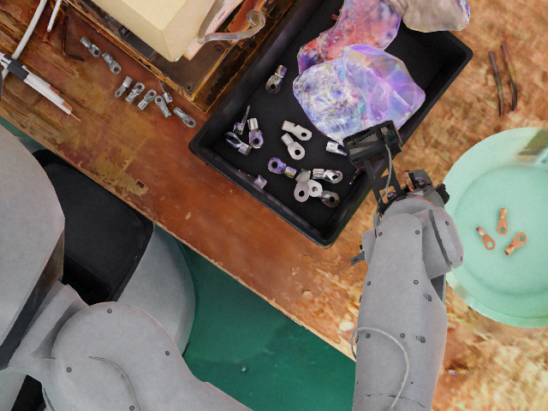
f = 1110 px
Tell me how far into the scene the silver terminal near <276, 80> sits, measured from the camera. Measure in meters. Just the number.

1.63

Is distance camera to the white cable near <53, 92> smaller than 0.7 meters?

No

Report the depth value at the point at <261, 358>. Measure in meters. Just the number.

2.33

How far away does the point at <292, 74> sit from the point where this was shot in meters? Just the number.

1.64

